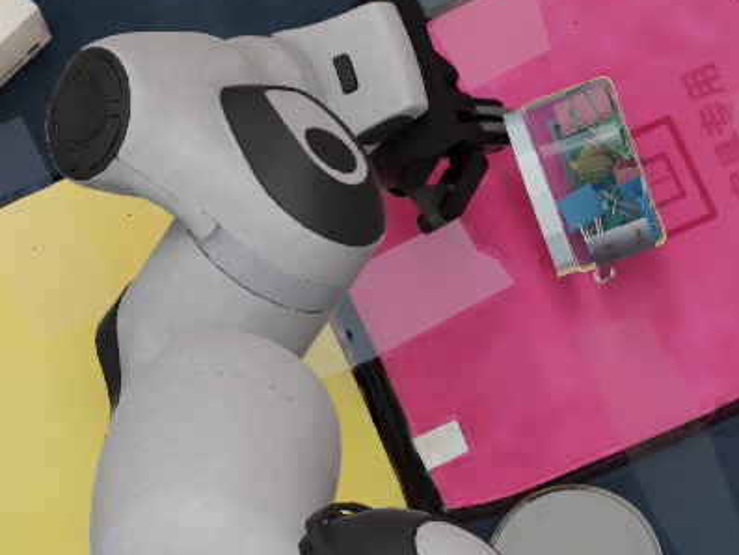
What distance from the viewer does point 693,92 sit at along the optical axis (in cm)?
251.8

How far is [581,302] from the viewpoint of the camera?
2.488m

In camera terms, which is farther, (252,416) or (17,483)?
(17,483)

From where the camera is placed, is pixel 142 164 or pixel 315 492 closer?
pixel 315 492

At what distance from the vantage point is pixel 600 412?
97.30 inches

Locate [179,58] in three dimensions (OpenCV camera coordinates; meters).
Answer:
(-0.097, -0.112, 2.200)

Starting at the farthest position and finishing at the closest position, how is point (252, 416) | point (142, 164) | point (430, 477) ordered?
point (430, 477) → point (142, 164) → point (252, 416)

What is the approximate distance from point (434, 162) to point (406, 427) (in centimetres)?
17.9

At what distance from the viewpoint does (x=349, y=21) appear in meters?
2.269

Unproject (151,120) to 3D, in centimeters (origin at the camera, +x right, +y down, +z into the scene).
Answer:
(-11.0, -7.9, 216.8)

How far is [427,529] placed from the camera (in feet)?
6.049

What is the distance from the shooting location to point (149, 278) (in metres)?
2.206

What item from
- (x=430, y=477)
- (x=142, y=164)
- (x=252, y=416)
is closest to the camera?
(x=252, y=416)

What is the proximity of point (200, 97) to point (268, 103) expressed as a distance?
0.036m

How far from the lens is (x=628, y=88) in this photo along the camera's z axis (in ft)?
8.266

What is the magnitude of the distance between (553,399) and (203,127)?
0.384 metres

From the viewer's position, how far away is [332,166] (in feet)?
7.131

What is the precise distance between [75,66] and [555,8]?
42.7 cm

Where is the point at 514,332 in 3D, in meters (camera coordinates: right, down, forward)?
(0.084, 0.032, 2.485)

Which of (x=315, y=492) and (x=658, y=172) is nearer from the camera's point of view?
(x=315, y=492)

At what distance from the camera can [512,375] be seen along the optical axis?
8.131ft

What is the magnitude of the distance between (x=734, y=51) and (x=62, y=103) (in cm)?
49.4

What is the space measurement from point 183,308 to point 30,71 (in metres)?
0.389
